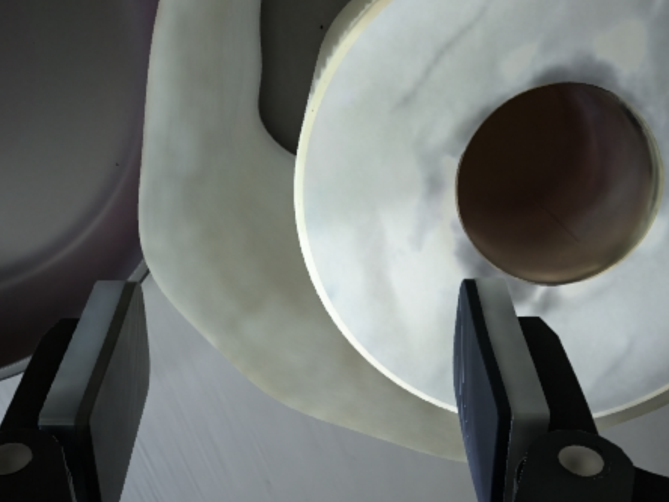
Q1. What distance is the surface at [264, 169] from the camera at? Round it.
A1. 39 centimeters

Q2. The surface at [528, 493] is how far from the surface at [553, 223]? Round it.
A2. 14 centimeters

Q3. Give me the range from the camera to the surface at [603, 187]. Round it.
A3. 22 centimeters

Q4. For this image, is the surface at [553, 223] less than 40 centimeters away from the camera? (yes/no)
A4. yes

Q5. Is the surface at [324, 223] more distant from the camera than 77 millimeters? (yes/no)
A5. yes

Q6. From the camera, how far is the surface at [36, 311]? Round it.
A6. 47 centimeters

